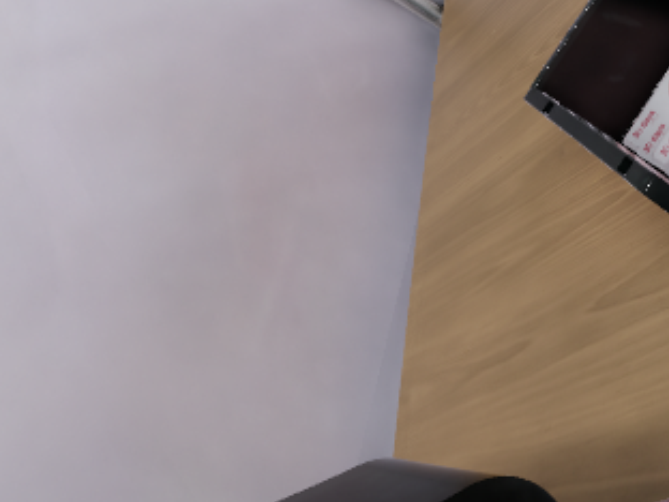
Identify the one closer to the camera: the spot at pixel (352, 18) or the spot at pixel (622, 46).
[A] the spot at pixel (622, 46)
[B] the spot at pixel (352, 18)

A

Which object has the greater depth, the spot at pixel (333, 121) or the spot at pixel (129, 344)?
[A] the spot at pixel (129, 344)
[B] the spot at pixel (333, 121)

B

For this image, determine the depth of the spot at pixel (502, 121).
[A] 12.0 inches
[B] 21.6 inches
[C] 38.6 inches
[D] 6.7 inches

B

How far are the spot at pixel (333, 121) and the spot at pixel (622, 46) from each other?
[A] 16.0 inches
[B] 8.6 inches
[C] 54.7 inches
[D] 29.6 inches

A

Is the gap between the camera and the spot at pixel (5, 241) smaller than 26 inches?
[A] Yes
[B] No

A

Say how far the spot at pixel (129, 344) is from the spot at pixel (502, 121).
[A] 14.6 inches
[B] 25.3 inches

A

